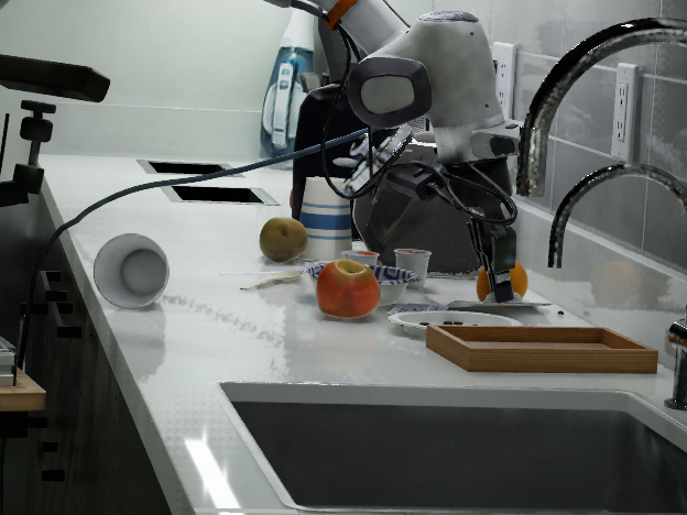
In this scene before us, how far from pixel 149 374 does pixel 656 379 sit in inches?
21.12

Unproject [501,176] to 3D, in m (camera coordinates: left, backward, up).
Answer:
(-0.190, -2.697, 0.097)

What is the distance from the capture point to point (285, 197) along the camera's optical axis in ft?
13.179

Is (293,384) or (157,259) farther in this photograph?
(157,259)

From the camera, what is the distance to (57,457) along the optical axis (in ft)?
11.763

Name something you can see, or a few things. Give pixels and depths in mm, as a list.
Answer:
- flat white rectangle [444, 299]: 2817 mm
- wooden tray [628, 342]: 2433 mm
- paper cup [120, 276]: 2712 mm
- red apple [356, 281]: 2611 mm

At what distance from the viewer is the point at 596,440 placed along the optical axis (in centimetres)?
226.3

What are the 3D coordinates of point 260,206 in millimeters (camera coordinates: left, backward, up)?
(142, -3841, 88)

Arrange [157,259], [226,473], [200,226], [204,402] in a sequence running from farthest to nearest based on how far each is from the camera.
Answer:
[200,226] → [157,259] → [204,402] → [226,473]

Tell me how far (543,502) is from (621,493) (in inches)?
3.12

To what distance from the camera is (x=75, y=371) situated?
10.576 feet

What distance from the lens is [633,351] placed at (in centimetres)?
236.5

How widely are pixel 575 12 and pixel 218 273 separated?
0.577 metres

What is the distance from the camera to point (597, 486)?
2268mm

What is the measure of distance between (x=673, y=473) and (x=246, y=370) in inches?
17.40

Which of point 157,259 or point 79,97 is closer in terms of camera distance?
point 79,97

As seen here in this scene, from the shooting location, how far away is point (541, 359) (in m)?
2.340

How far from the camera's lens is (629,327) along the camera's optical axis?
254.9cm
